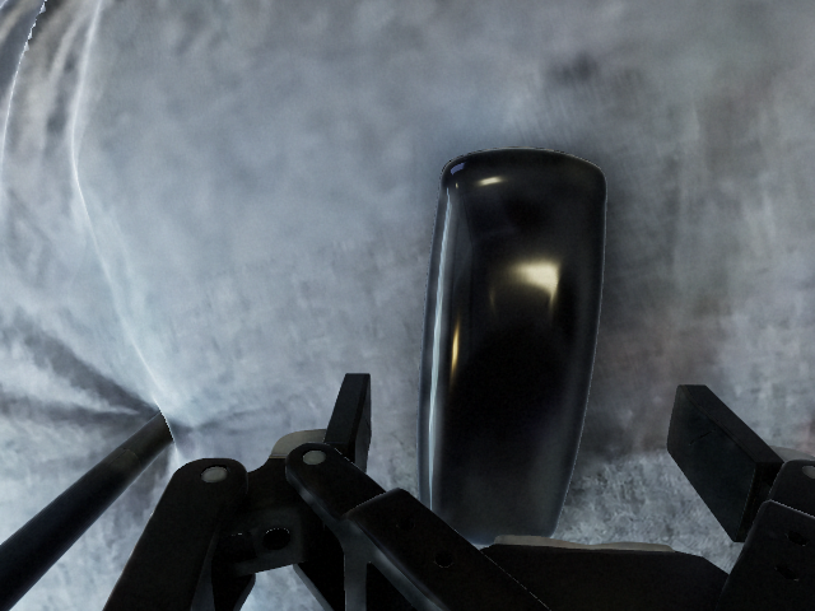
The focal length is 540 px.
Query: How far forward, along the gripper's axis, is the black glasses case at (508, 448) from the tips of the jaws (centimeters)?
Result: Approx. 2.4 cm.
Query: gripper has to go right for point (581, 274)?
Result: Yes.
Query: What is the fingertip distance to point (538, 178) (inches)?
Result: That's about 2.7 in.
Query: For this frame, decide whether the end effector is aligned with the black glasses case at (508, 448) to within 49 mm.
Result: Yes.
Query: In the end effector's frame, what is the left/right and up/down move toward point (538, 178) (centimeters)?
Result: The in-plane displacement from the gripper axis to point (538, 178) amounts to 0.9 cm to the right and 6.0 cm up.
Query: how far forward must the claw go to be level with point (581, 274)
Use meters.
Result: 0.025 m ahead.
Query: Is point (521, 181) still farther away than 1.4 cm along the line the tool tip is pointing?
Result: Yes.
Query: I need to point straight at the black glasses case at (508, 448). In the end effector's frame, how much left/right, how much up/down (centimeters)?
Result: Go 0.5 cm to the right and 3.7 cm down.
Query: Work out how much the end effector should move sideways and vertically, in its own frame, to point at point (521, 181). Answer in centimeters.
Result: The sideways and vertical offset from the gripper's axis to point (521, 181) is 0.4 cm to the right and 5.9 cm up.
